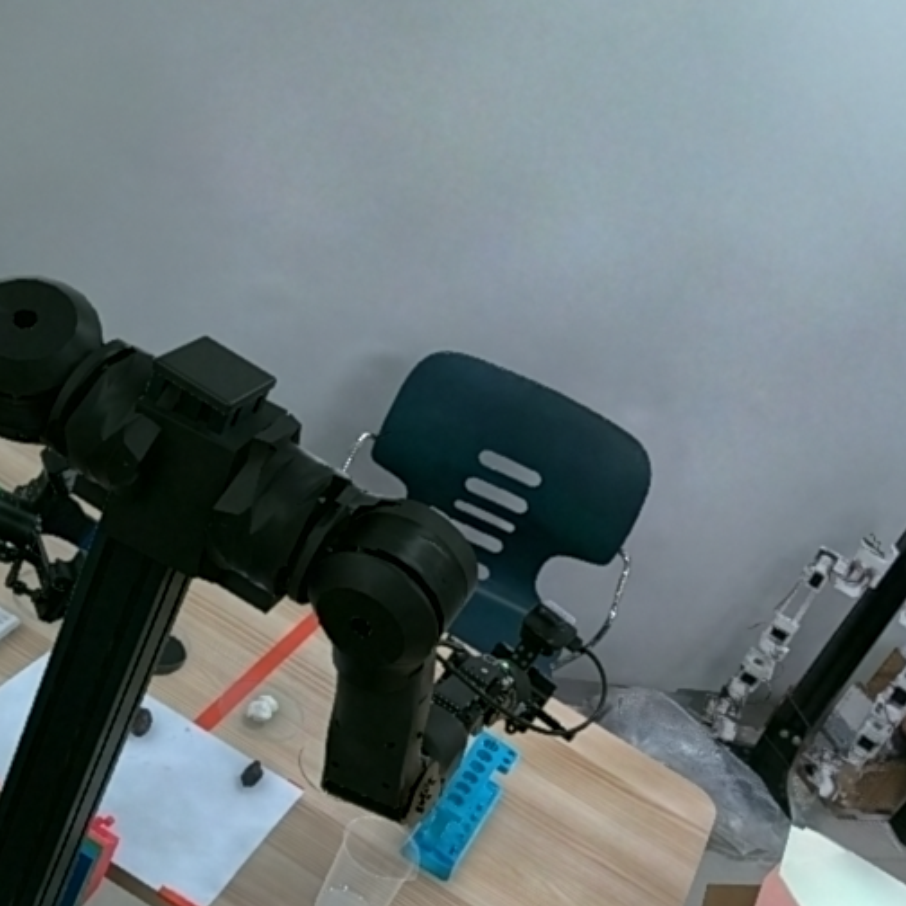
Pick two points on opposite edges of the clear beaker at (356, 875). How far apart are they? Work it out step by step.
True span ≈ 6.5 cm
Edge pixels: (332, 865), (397, 892)
Span in the image = √((397 − 332)² + (892 − 865)²) = 70 px
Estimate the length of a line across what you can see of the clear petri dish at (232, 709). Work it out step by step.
True span ≈ 9.6 cm
Edge pixels: (219, 697), (303, 725)
Span in the image = √((303 − 219)² + (725 − 697)²) = 89 px
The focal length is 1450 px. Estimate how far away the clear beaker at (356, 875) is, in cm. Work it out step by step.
Depth = focal length × true span / span in the image = 1450 × 6.5 / 70 = 134.6 cm
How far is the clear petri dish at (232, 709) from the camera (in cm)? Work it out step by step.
Depth = focal length × true span / span in the image = 1450 × 9.6 / 89 = 156.4 cm
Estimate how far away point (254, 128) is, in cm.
213.7
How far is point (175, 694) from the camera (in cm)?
152.2
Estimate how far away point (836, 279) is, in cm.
269.0
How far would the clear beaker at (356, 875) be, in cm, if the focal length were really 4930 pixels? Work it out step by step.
Depth = focal length × true span / span in the image = 4930 × 6.5 / 70 = 457.8 cm
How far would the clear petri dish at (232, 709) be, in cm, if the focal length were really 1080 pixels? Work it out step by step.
Depth = focal length × true span / span in the image = 1080 × 9.6 / 89 = 116.5 cm
